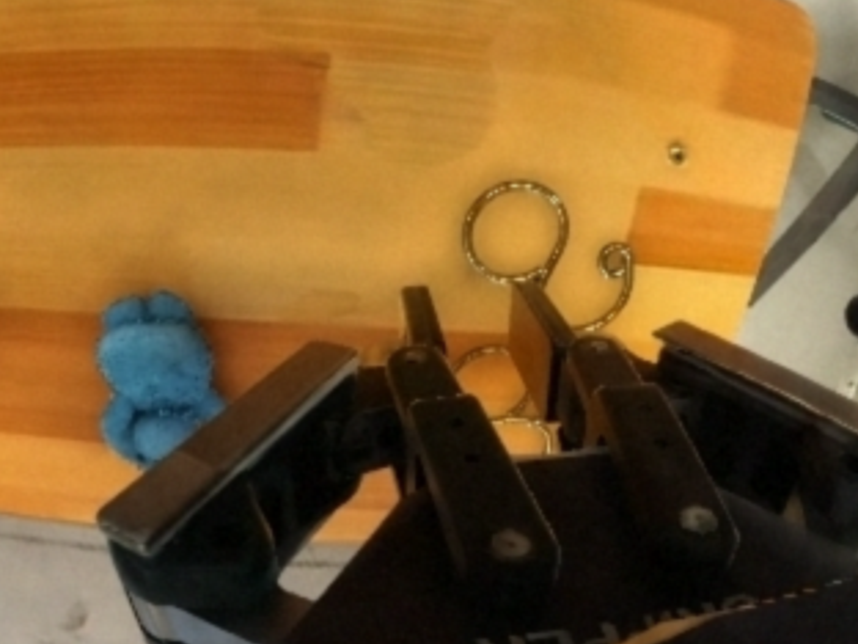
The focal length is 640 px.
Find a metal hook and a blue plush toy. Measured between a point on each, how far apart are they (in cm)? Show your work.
Metal hook: pixel (515, 185), depth ≈ 19.6 cm
Blue plush toy: pixel (138, 353), depth ≈ 19.4 cm
Offset in the image plane ≈ 13.0 cm
Depth offset = 19.6 - 19.4 = 0.2 cm
Total distance = sqrt(offset in the image plane^2 + depth offset^2) = sqrt(13.0^2 + 0.2^2) = 13.0 cm
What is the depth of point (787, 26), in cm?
17.3
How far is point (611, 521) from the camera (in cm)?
8.3
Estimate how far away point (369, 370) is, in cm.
13.2
